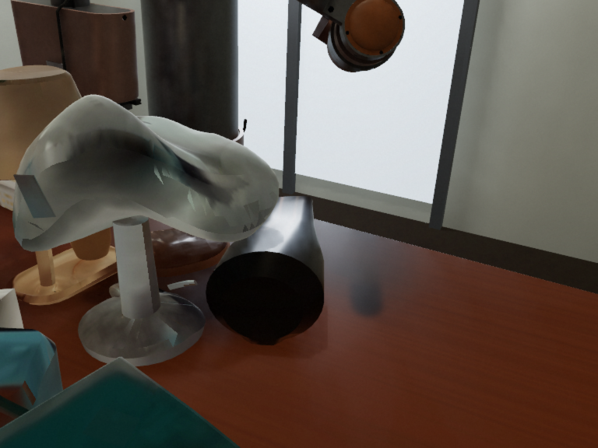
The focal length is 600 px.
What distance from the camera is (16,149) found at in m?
0.415

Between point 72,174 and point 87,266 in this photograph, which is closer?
point 72,174

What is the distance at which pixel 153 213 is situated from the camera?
1.207 ft

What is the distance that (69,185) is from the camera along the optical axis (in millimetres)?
349

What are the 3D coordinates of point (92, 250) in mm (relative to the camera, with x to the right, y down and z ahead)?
(-180, 23, 521)

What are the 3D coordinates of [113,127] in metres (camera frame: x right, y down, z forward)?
(-0.113, -0.059, 0.365)

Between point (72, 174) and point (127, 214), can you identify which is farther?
point (127, 214)

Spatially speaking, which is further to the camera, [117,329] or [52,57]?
[52,57]

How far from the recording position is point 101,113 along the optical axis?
1.217ft

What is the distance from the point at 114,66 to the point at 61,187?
0.246 meters

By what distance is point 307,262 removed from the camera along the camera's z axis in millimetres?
424

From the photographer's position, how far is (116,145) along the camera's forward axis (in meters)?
0.357

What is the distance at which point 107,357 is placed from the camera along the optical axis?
41.7cm

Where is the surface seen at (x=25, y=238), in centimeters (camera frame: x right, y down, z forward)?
(-16.6, 0.9, 36.3)

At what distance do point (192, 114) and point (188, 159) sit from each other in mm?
622

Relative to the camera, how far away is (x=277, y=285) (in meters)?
0.411

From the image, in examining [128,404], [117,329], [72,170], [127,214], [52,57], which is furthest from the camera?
[52,57]

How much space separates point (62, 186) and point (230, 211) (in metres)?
0.102

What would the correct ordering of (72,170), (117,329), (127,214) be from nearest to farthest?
(72,170)
(127,214)
(117,329)

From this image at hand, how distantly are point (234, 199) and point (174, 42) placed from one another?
24.36 inches

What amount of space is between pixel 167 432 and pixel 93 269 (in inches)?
13.65

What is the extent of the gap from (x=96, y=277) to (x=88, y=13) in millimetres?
237

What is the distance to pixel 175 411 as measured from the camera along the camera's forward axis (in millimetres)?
222
